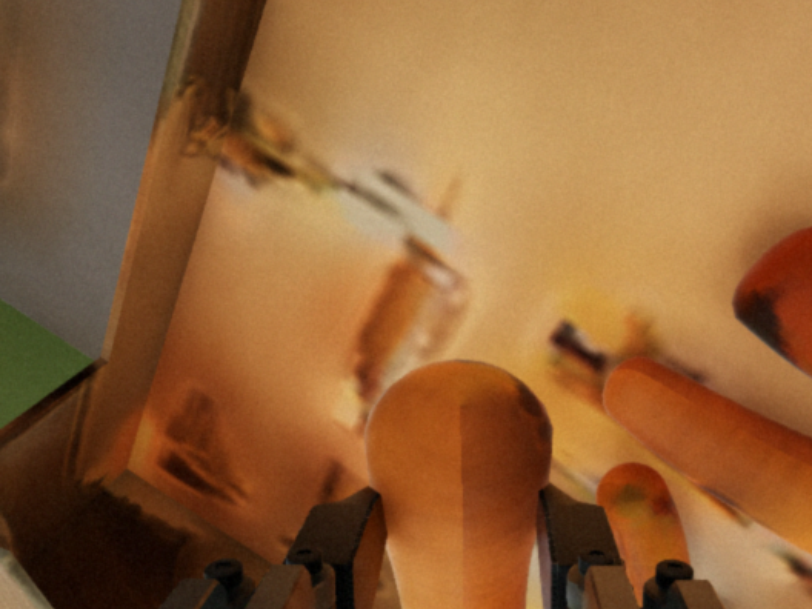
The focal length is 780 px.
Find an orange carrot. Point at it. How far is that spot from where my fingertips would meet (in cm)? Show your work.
Where the fingertips would meet: at (463, 487), depth ~ 20.2 cm
Orange carrot: at (460, 537), depth ~ 17.6 cm
Forward = object depth - fingertip depth = 17.6 - 20.2 = -2.6 cm
Right of the fingertips ~ 0.0 cm
Down from the fingertips ~ 0.6 cm
Distance = sqrt(forward**2 + right**2 + down**2) = sqrt((-2.6)**2 + 0.0**2 + 0.6**2) = 2.7 cm
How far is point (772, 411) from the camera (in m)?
0.279
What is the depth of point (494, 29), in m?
0.242
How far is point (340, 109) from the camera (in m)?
0.273
